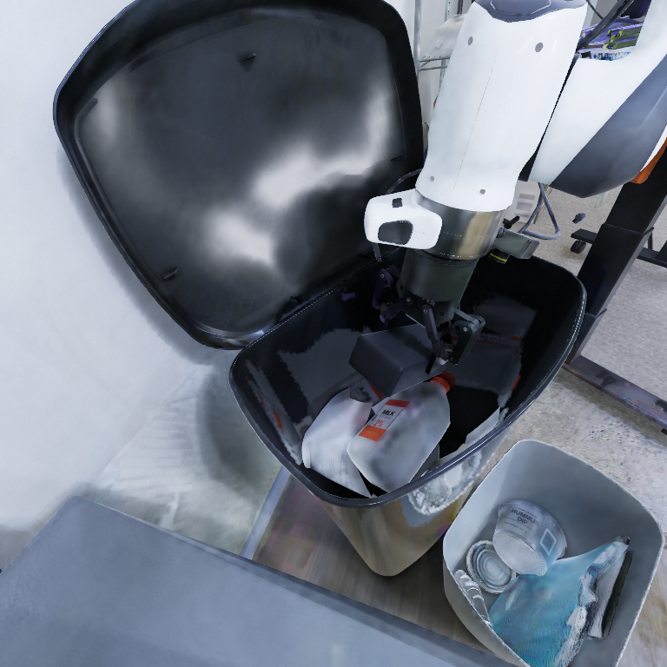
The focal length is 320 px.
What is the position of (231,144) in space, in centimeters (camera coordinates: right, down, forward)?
(-11.1, -20.6, 34.6)

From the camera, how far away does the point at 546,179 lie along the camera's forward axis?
30.5cm

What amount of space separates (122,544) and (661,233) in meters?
2.12

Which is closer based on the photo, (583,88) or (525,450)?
(583,88)

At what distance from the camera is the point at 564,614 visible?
461mm

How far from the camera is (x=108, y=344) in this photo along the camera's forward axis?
0.34 metres

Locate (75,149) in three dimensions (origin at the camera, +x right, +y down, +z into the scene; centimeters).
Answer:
(-21.1, -15.0, 25.9)

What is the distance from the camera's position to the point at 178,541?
179 mm

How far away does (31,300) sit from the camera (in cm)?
27.1

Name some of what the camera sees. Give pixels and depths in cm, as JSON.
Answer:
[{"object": "dark rectangular block", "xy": [381, 350], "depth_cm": 38.5}, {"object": "light blue wrapper", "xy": [564, 616], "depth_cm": 45.9}, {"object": "milk jug", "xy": [385, 434], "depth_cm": 56.1}, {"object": "plastic tub", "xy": [531, 525], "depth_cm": 58.4}]

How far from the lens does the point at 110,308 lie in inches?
13.21

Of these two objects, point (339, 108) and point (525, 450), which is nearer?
point (339, 108)

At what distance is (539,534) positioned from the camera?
573 mm

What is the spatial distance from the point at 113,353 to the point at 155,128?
0.23 meters

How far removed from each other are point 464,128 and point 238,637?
0.34 metres

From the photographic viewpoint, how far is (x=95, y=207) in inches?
10.23

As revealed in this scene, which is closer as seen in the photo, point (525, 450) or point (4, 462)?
point (4, 462)

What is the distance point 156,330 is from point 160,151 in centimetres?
20.0
